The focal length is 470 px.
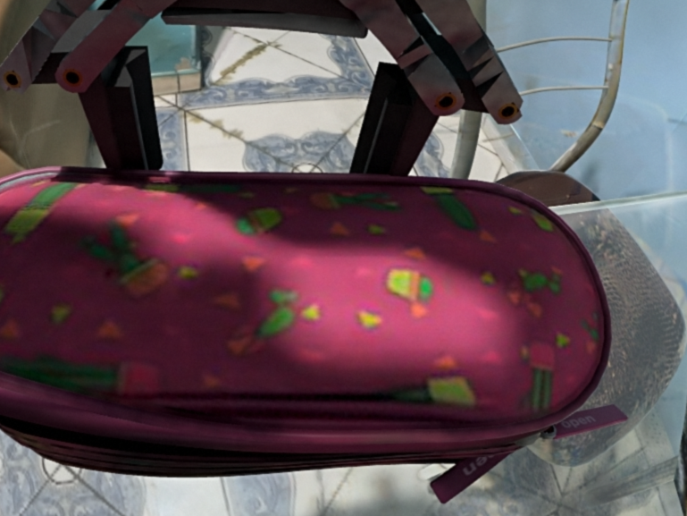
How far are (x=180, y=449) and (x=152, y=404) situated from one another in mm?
46

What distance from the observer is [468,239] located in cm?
13.3

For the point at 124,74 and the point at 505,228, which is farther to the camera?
the point at 505,228

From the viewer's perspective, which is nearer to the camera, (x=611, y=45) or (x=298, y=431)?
(x=298, y=431)

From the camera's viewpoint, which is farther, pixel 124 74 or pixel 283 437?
pixel 124 74

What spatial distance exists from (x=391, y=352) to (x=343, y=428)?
2.1cm

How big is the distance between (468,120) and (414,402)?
41.8 cm

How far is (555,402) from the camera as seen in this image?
0.113 meters

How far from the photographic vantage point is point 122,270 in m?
0.103

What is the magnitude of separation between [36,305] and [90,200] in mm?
39

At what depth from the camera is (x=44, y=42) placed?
9.4 centimetres

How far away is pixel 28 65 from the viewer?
0.096m

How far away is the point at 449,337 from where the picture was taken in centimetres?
11.2

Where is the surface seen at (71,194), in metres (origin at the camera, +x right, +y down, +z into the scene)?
(-0.079, -0.017, 0.118)

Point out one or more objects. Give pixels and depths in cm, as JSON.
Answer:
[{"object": "pink zip pouch", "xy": [354, 332], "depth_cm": 10.9}, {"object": "chair", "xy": [539, 181], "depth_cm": 69.1}]

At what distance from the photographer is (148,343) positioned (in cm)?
9.6

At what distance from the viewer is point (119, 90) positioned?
0.115m

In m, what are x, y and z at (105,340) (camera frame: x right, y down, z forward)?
(-0.052, 0.019, 0.093)
